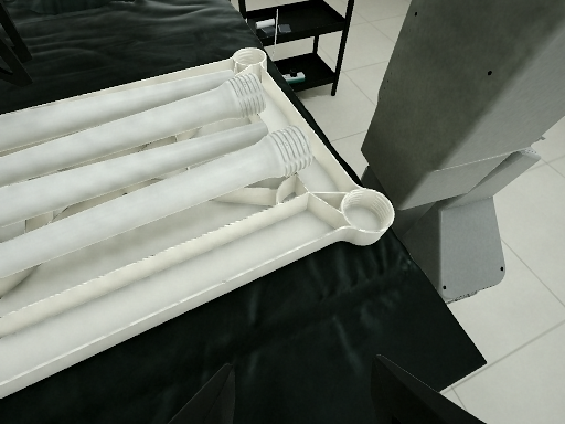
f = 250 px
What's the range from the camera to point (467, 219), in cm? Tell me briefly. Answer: Somewhere near 65.1 centimeters.
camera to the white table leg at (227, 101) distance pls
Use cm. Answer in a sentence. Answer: It's 32.1 centimeters away.
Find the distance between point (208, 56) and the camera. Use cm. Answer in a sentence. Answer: It's 51.5 centimeters away.
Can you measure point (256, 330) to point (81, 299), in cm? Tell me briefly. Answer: approx 18.4 centimeters
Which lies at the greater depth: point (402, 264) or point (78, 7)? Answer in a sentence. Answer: Point (78, 7) is farther.
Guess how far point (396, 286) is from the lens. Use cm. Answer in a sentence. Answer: I'd estimate 27.5 centimeters.
